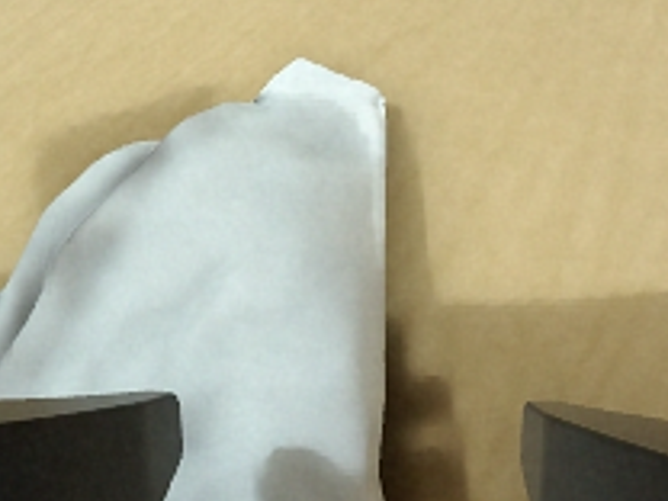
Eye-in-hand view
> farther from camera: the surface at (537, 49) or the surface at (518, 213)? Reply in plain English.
The surface at (537, 49), by depth.
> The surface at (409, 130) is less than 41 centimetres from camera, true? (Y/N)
Y
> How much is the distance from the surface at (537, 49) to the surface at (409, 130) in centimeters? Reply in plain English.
That's roughly 5.1 centimetres.
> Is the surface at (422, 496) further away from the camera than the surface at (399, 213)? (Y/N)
N
